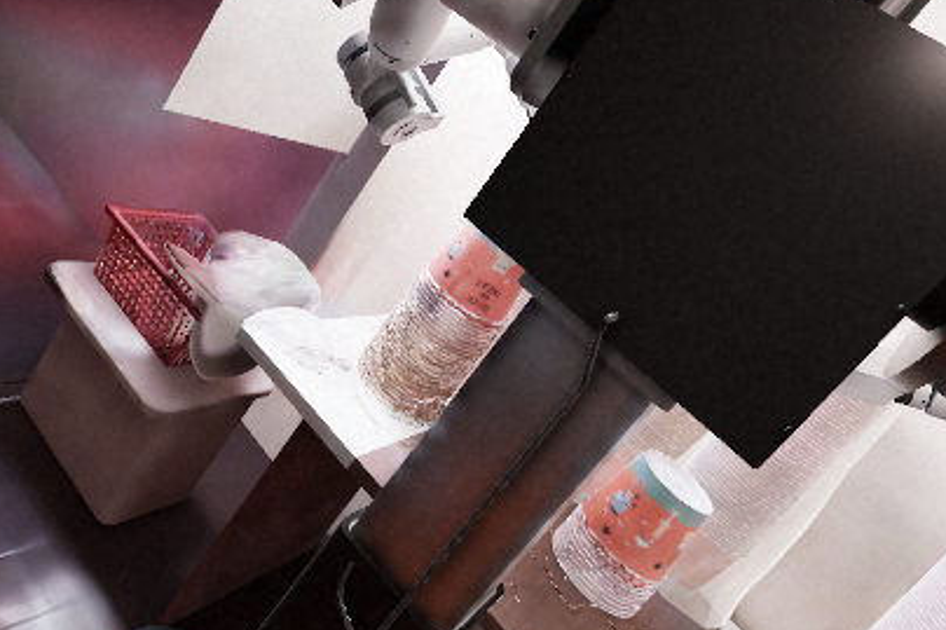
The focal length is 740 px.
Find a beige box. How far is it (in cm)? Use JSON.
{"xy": [83, 389], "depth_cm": 149.9}
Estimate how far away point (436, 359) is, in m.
1.229
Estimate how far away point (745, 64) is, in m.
0.507
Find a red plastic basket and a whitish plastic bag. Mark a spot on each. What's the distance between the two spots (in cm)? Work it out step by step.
Red plastic basket: at (160, 319), depth ≈ 140.0 cm
Whitish plastic bag: at (244, 282), depth ≈ 131.2 cm
Offset in the image plane ≈ 19.7 cm
Depth offset = 140.0 − 131.2 = 8.8 cm
Straight-line distance = √(offset in the image plane² + depth offset²) = √(19.7² + 8.8²) = 21.6 cm
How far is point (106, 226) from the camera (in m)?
2.308
